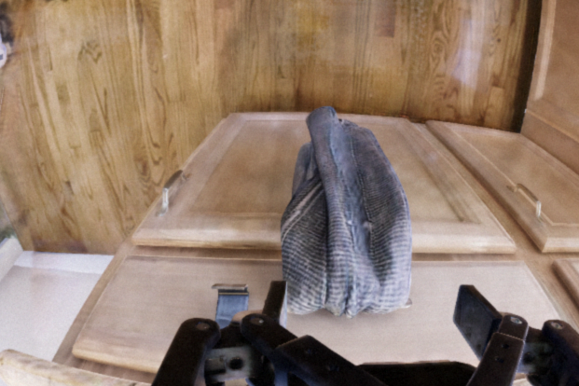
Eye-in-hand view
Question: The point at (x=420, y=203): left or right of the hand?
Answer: Right.

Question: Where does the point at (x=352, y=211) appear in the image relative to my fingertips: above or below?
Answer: Above.

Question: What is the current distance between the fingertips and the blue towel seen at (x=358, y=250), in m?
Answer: 0.094 m.

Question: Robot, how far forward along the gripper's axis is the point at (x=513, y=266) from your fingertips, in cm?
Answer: 15.2 cm.

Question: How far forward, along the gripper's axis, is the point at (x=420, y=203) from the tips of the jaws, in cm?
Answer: 28.4 cm.

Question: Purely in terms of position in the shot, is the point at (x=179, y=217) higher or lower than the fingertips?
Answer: Higher.

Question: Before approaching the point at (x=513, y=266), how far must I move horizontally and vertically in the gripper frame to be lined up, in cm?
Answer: 19.5 cm right; 4.2 cm down.

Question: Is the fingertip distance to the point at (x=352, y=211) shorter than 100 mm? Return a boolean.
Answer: False

